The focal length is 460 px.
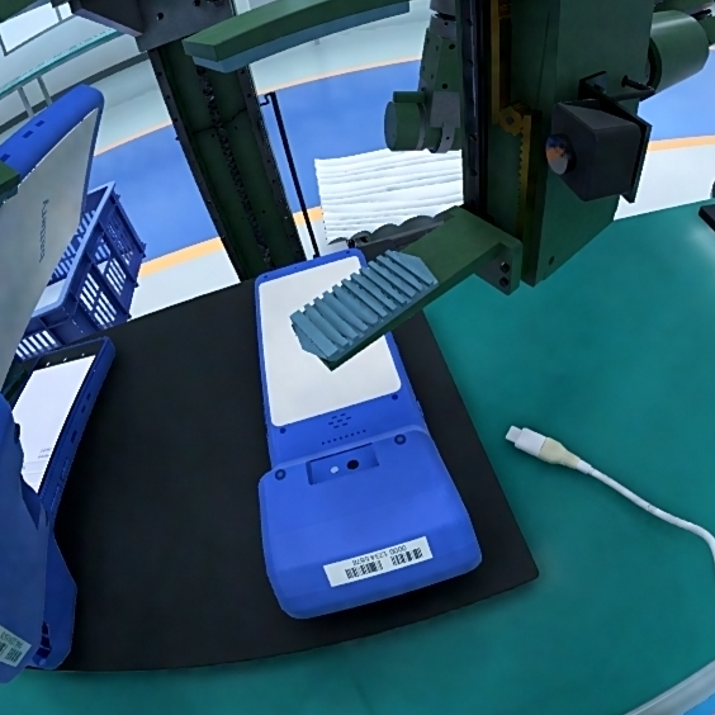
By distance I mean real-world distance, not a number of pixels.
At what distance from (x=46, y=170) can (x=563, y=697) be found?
0.30 meters

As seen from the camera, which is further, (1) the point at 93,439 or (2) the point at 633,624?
(1) the point at 93,439

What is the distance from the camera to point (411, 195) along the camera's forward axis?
46.46 inches

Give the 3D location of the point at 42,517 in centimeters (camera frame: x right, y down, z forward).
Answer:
(-9.5, 4.8, 10.9)

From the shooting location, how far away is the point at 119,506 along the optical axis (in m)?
0.24

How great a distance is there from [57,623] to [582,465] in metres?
0.29

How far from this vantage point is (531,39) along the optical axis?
0.346 ft

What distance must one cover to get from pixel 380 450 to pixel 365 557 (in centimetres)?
4.2

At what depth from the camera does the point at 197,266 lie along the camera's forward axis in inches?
62.98

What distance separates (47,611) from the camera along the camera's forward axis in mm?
176

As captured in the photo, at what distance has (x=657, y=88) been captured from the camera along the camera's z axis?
0.15 m

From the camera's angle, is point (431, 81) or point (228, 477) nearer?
point (228, 477)

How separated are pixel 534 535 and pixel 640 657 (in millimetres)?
82

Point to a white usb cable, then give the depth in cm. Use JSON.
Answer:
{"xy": [528, 436], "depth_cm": 22.0}

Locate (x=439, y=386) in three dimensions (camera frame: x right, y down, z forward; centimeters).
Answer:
(4.5, 1.6, 24.9)

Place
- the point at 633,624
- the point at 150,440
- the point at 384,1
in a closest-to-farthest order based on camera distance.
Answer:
the point at 384,1
the point at 633,624
the point at 150,440

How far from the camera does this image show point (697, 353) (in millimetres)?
230

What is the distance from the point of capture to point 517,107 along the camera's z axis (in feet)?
0.40
